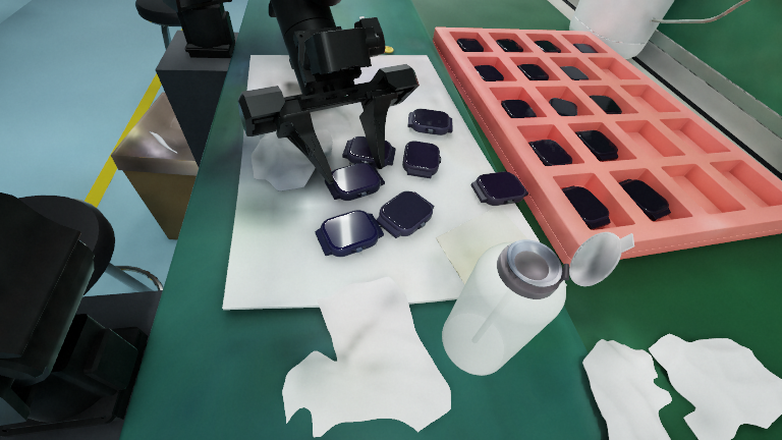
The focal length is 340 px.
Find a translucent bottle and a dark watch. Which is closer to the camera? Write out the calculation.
Translucent bottle: pixel (495, 295), depth ≈ 19.8 cm
Dark watch: pixel (428, 116), depth ≈ 47.0 cm
Depths: 19.8 < 47.0
Closer: translucent bottle
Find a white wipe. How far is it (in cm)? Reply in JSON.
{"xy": [606, 368], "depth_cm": 28.7}
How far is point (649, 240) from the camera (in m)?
0.360
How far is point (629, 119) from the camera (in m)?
0.508
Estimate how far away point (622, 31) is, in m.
0.674
